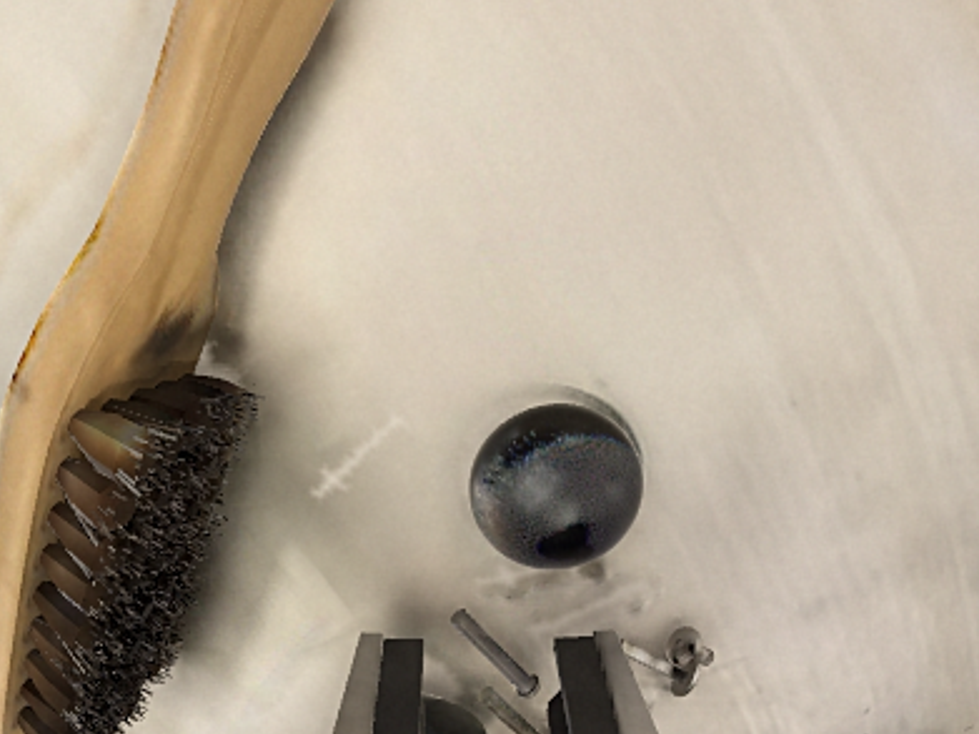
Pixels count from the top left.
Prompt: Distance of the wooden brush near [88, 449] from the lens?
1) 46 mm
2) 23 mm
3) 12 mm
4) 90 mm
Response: 4

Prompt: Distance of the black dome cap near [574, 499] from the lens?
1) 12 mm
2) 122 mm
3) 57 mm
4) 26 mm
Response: 2

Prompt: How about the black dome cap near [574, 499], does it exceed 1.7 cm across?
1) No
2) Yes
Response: 2

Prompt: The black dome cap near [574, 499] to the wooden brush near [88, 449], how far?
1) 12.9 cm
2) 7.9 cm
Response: 2

